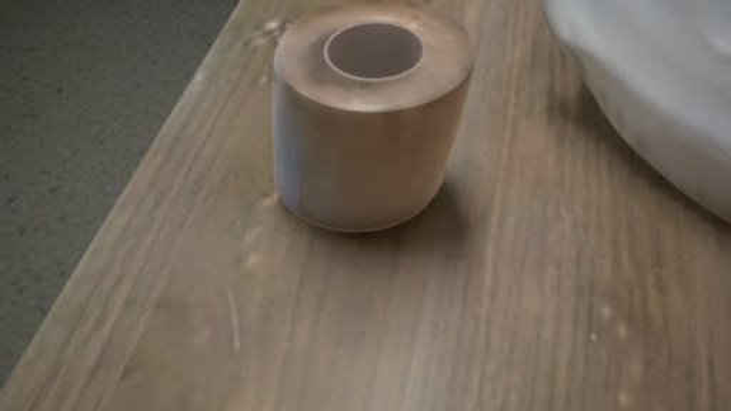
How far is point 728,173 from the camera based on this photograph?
0.822ft

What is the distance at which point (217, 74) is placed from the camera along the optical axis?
34.0 cm

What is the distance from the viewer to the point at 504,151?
299 mm

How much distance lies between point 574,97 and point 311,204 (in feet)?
0.376

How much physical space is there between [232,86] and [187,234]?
8.0 cm

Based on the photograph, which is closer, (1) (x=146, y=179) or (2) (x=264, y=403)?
(2) (x=264, y=403)

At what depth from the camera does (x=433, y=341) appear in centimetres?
24.1

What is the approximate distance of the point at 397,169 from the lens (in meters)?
0.246

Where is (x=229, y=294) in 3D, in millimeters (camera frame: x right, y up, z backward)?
(-40, -26, -257)

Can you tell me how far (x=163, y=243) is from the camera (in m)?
0.273

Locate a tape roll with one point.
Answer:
(354, 154)

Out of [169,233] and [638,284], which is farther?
[169,233]

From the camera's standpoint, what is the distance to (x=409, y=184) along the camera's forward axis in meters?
0.256

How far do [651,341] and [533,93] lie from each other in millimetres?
117

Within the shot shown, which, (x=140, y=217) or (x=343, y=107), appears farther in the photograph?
(x=140, y=217)

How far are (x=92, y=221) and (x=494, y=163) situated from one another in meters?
1.359

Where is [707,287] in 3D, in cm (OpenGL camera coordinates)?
(9.9, -2.4, -25.2)

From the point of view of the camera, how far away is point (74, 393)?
0.233m
